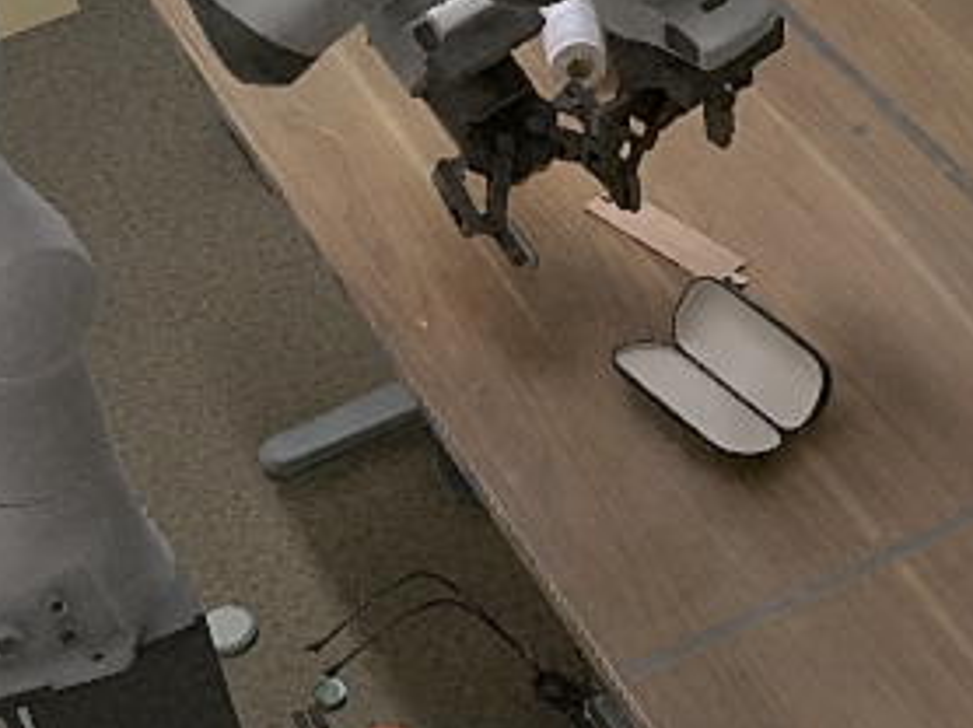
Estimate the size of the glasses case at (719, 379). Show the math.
True size ≈ 11.3 cm
Endpoints: (678, 426), (776, 316)
Apparent size = √((776 − 678)² + (426 − 316)²) = 147 px
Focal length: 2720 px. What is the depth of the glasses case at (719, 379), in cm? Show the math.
Depth = focal length × true size ÷ apparent size = 2720 × 11.3 ÷ 147 = 209.1 cm
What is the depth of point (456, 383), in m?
2.081
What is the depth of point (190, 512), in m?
3.259
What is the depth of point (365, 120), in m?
2.330
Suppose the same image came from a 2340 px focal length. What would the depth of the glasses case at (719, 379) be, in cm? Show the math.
Depth = focal length × true size ÷ apparent size = 2340 × 11.3 ÷ 147 = 179.9 cm
